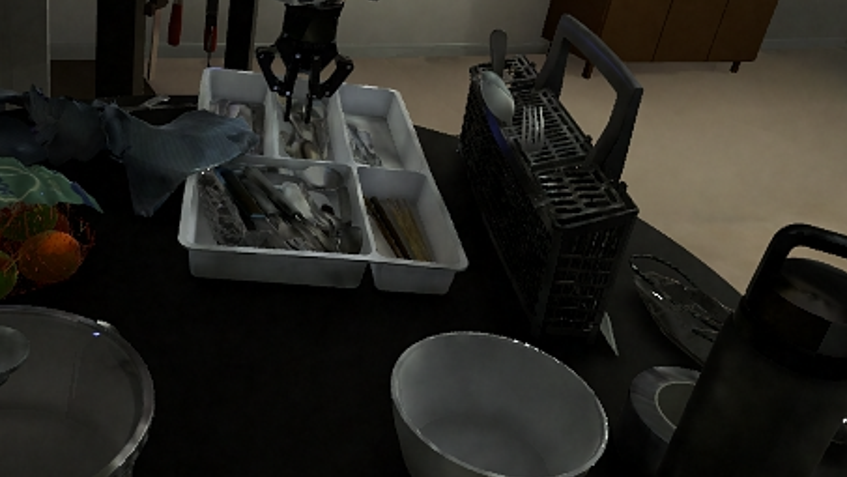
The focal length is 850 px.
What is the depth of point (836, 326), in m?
0.481
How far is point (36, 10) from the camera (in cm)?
210.0
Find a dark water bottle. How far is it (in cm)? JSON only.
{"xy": [769, 390], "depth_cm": 50.5}
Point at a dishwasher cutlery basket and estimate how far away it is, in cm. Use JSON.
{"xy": [520, 210], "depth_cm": 89.5}
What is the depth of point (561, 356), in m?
0.825
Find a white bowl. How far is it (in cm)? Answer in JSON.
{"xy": [522, 451], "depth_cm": 68.5}
